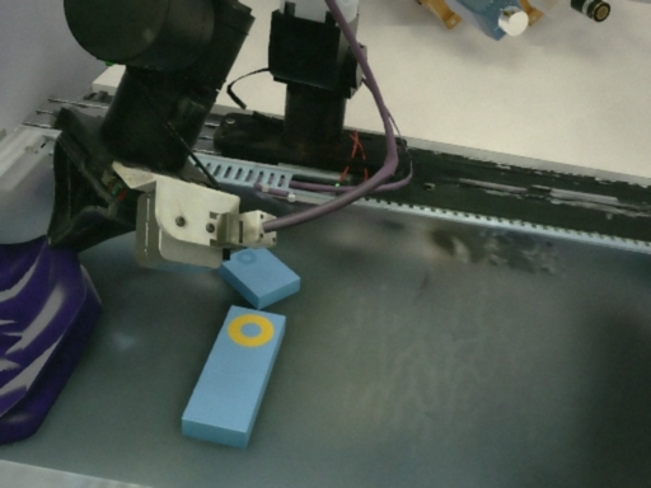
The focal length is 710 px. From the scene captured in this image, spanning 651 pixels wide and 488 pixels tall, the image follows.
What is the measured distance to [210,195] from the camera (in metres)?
0.388

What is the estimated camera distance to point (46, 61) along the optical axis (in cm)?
79.9

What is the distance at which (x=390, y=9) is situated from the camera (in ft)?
3.823

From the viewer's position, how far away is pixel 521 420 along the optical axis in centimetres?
49.0

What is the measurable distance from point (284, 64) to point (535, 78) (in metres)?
0.480

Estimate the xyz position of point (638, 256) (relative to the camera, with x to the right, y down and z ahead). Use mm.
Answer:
(295, 11, 665)

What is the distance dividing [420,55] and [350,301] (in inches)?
22.07

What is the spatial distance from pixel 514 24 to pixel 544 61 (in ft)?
0.381

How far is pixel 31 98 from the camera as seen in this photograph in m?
0.780

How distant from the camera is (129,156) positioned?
0.415 m

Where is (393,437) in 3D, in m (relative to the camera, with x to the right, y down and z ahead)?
(0.045, 0.128, 0.467)

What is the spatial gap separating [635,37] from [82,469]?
110.8cm

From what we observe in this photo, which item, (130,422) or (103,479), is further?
(130,422)

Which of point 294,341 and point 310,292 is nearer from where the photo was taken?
point 294,341

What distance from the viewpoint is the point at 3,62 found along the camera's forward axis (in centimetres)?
71.4

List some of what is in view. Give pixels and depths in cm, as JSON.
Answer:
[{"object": "pale blue box", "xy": [238, 385], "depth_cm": 46.6}]

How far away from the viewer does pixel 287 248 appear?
619mm

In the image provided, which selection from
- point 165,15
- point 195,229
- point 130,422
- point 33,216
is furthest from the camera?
point 33,216
